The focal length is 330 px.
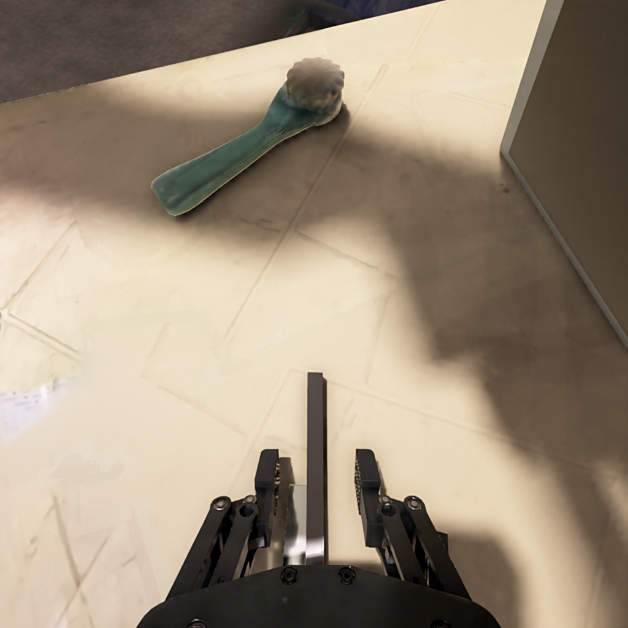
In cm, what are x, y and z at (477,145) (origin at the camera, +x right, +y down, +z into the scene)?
(10.8, -11.1, 21.6)

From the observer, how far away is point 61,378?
17.1 cm

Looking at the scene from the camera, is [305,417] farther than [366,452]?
Yes

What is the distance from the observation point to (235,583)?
3.54 inches

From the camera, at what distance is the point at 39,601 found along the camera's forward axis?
0.468 feet

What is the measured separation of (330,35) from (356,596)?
0.326m

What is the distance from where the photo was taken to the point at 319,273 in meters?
0.189

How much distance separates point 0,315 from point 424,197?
253mm

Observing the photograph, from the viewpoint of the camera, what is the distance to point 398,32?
248mm

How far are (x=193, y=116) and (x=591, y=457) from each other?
0.305m

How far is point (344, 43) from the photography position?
0.244 m

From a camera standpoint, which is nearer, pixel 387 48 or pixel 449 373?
pixel 449 373

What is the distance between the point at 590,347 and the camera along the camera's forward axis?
6.93 inches

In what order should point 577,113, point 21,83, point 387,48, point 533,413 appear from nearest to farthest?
1. point 577,113
2. point 533,413
3. point 387,48
4. point 21,83

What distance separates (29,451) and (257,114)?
9.27 inches

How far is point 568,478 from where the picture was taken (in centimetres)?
15.7

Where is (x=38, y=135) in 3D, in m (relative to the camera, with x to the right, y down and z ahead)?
(-0.183, -0.119, 0.218)
